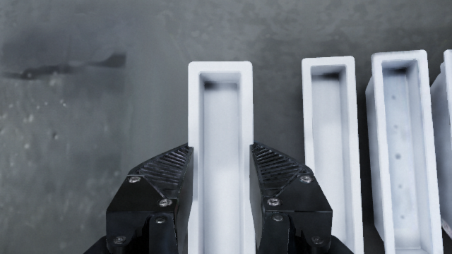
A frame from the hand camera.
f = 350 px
What move do the gripper fingers need, in their own frame, to reach the housing near (400,232) (metres)? Reply in plain English.
Looks like 0.119 meters to the right, 0.060 meters down and 0.025 meters forward.
